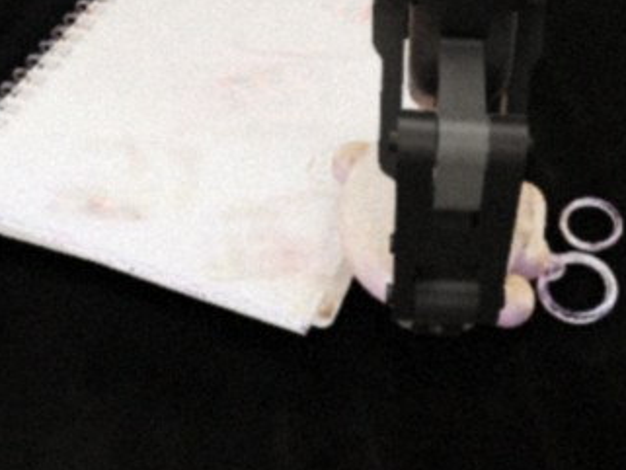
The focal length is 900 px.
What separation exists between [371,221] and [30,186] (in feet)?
0.41

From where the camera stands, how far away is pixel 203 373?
1.001ft

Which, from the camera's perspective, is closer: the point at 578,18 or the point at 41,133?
the point at 41,133

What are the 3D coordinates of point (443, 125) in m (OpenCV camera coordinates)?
(0.024, -0.020, 0.163)

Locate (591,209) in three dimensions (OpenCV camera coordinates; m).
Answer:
(0.106, -0.009, 0.332)

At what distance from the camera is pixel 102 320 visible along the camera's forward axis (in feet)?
1.04

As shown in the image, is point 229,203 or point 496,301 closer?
point 496,301

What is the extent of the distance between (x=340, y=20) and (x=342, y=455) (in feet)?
0.61

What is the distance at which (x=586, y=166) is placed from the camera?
1.127ft

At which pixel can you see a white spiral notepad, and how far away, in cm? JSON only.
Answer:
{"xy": [272, 34], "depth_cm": 37.8}

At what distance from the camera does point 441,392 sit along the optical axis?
29.5 centimetres

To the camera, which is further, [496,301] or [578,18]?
[578,18]

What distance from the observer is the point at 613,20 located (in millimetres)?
389

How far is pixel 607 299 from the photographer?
30.3cm

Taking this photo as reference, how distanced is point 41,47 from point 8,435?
169 mm

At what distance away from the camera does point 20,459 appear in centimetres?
29.3

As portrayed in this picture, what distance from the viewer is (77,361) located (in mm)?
310

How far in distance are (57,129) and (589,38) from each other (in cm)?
22.2
